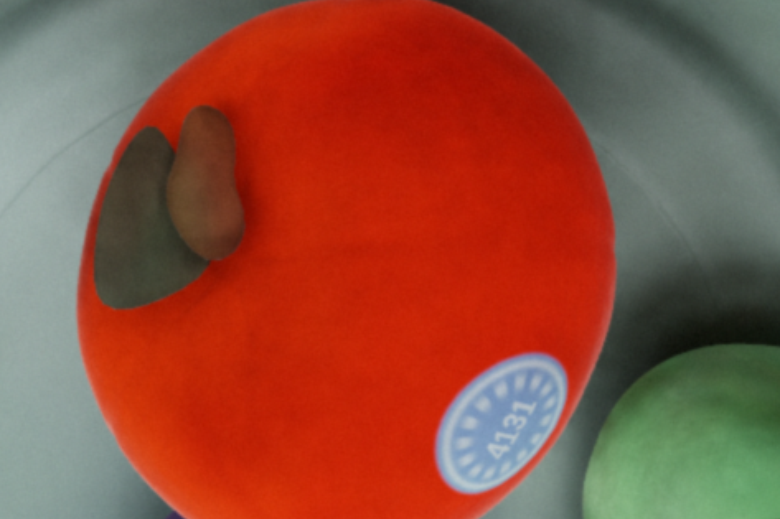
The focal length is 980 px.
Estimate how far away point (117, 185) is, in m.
0.121
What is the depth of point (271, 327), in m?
0.123
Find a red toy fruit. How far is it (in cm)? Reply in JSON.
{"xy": [431, 249], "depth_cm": 11.6}
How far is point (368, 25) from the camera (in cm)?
12.8
